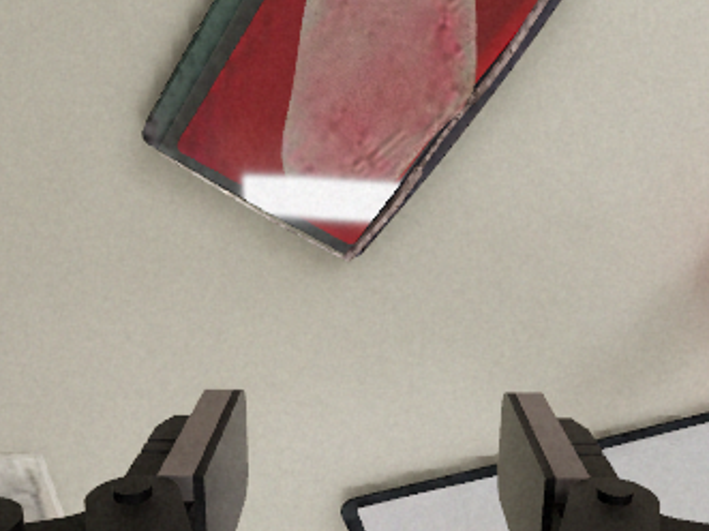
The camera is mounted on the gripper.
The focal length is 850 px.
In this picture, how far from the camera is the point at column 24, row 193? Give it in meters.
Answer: about 0.302 meters
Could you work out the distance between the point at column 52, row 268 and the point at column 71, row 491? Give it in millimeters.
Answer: about 123 millimeters
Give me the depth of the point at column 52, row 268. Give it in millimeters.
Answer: about 320 millimeters
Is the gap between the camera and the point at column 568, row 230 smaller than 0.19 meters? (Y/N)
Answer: N
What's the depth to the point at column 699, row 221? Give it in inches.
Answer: about 12.3 inches
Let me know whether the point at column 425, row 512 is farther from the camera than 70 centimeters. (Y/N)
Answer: N
